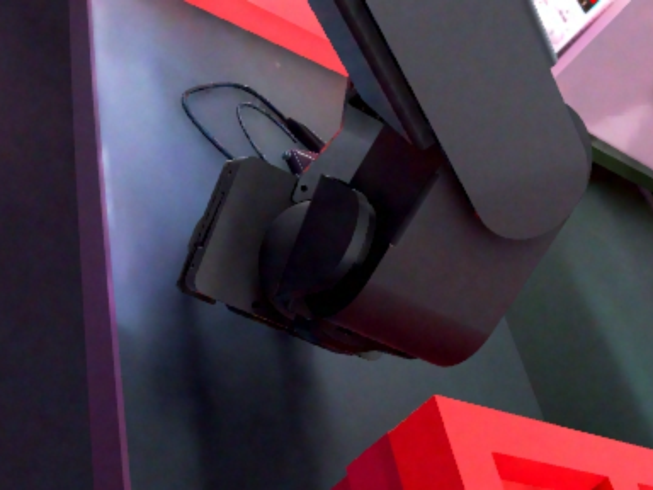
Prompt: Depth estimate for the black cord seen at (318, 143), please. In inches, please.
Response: 26.1 in.

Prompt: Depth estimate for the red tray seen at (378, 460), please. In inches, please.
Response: 12.5 in.

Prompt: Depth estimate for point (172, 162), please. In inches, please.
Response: 22.1 in.

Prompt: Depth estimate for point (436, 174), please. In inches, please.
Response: 12.5 in.

